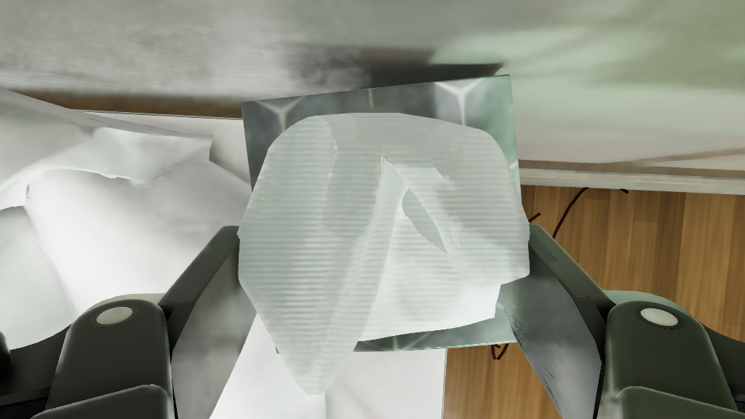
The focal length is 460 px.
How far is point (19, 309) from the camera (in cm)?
21.9
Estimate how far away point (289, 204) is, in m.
0.088
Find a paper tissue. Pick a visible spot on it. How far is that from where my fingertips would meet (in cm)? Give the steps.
Where the fingertips would meet: at (380, 257), depth ≈ 11.3 cm
Paper tissue: at (332, 257), depth ≈ 7.2 cm
Ahead = object depth − fingertip depth = 7.2 − 11.3 = -4.1 cm
Right of the fingertips ≈ -0.8 cm
Down from the fingertips ≈ -0.4 cm
Distance = √(ahead² + right² + down²) = √((-4.1)² + (-0.8)² + (-0.4)²) = 4.2 cm
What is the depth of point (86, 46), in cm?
19.5
